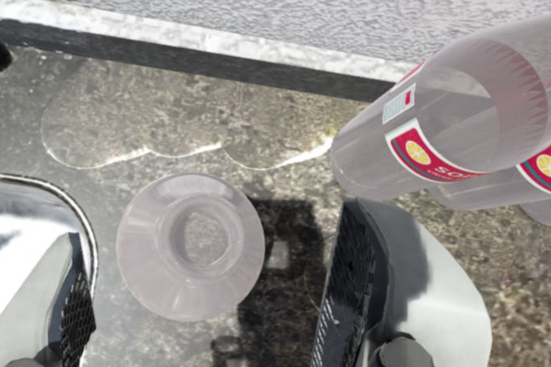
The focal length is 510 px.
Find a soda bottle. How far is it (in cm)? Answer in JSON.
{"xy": [214, 255], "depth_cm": 47.1}
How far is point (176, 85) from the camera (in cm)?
49.1
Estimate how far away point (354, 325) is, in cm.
10.1
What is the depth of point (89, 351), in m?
0.456
